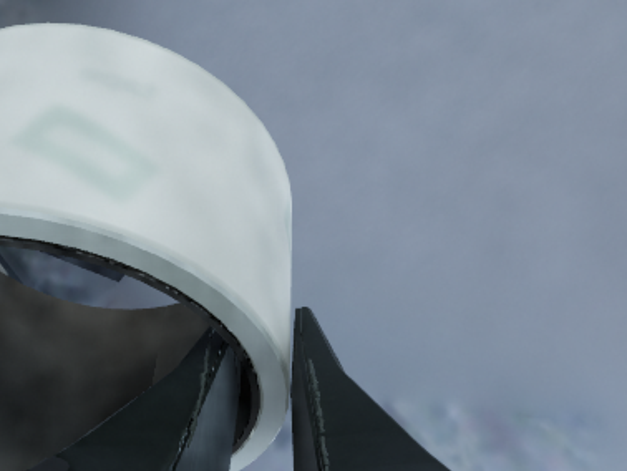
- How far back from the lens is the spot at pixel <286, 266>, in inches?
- The spot at pixel <286, 266> sits about 5.4in away.
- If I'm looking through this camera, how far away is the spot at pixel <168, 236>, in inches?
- I'd say 4.1in.
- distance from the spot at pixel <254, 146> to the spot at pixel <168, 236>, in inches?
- Approximately 1.6in.
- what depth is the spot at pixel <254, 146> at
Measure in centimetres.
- Approximately 14.0cm.
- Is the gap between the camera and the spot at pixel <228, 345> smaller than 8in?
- Yes.
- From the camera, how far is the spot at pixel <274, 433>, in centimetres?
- Roughly 13.5cm from the viewpoint.
